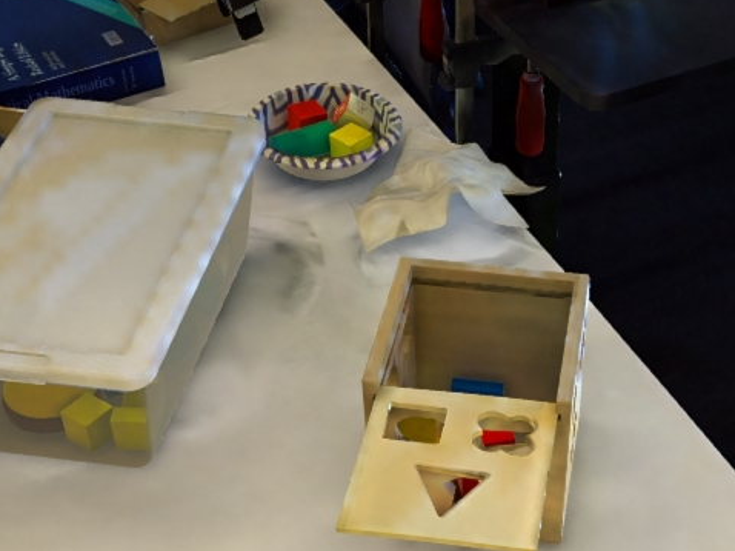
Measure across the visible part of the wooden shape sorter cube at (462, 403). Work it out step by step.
Real size ≈ 16.0 cm
Edge pixels: (363, 392), (579, 417)
Apparent size = sqrt((579 - 363)^2 + (417 - 392)^2) = 217 px
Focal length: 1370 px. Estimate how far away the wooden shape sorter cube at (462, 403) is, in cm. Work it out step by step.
Distance = focal length * real size / apparent size = 1370 * 16.0 / 217 = 101.0 cm
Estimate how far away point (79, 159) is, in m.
1.130
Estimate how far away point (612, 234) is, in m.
2.530
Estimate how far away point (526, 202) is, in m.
1.541
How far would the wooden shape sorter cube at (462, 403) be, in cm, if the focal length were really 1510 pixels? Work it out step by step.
Distance = focal length * real size / apparent size = 1510 * 16.0 / 217 = 111.3 cm
